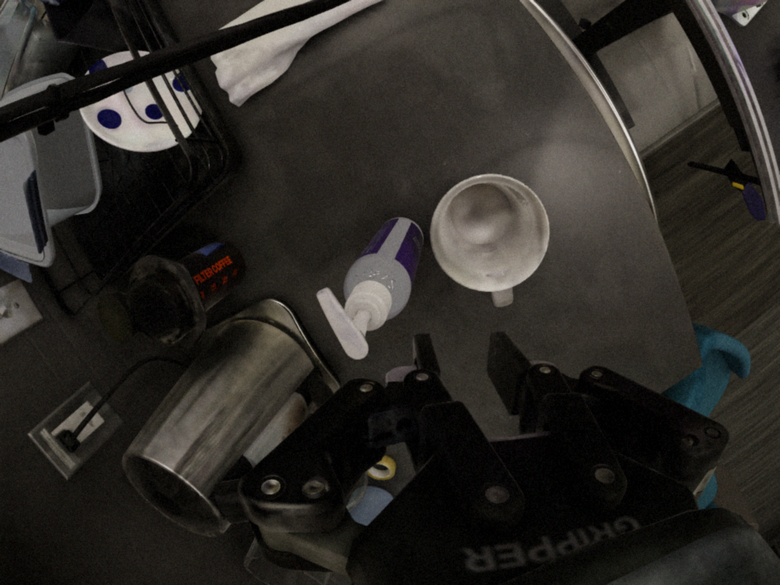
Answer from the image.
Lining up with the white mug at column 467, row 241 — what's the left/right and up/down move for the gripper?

Jog 5.1 cm right and 1.7 cm up.

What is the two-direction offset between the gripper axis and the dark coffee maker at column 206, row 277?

The in-plane displacement from the gripper axis to the dark coffee maker at column 206, row 277 amounts to 21.4 cm left and 1.4 cm down.

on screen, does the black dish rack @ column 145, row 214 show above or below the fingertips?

In the photo, the black dish rack @ column 145, row 214 is above the fingertips.

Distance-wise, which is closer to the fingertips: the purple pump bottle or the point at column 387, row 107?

Closest is the purple pump bottle.

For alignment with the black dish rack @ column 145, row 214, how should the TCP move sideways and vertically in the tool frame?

Shift it 33.8 cm left and 5.2 cm up.

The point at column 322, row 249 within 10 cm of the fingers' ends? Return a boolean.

false

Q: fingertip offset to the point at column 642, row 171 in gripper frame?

29.1 cm right, 10.9 cm up and 24.9 cm forward in the hand's frame.

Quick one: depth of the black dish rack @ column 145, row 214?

Somewhere near 40.6 cm.

